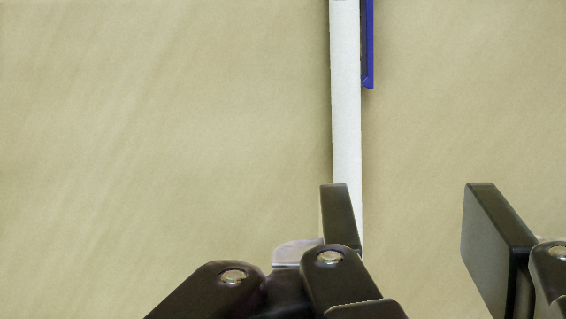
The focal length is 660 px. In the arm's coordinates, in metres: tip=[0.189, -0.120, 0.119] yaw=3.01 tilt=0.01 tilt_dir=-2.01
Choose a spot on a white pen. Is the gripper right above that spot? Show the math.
White pen: at (350, 26)
Going straight down, the gripper lands at: (367, 132)
Offset right in the image ≈ -0.007 m
Offset up in the image ≈ 0.040 m
Image right, in the arm's axes = (cos(yaw), sin(yaw)) = (cos(3.01), sin(3.01)) = (-0.991, 0.131)
Image up, in the arm's axes = (-sin(yaw), cos(yaw)) = (-0.131, -0.991)
Move = offset right × image right + offset up × image up = -0.007 × (-0.991, 0.131) + 0.040 × (-0.131, -0.991) = (0.002, -0.041) m
New position = tip + move = (0.189, -0.120) + (0.002, -0.041) = (0.191, -0.161) m
Length of the move = √(0.002² + (-0.041)²) = 0.041 m
Lined up (within 0.02 m)? 0.041 ≥ 0.02, so no
